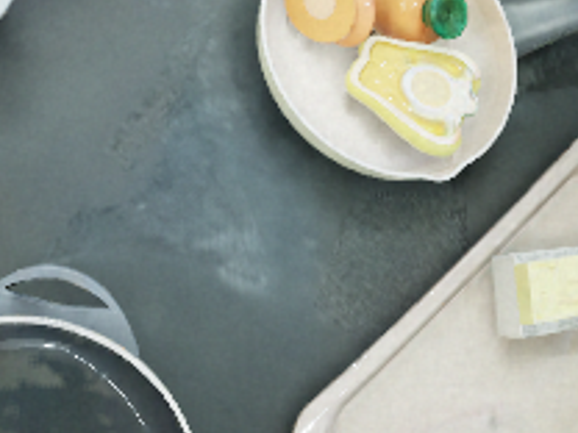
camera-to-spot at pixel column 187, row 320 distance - 26.4cm
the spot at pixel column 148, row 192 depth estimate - 26.7cm
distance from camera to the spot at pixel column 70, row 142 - 26.1cm
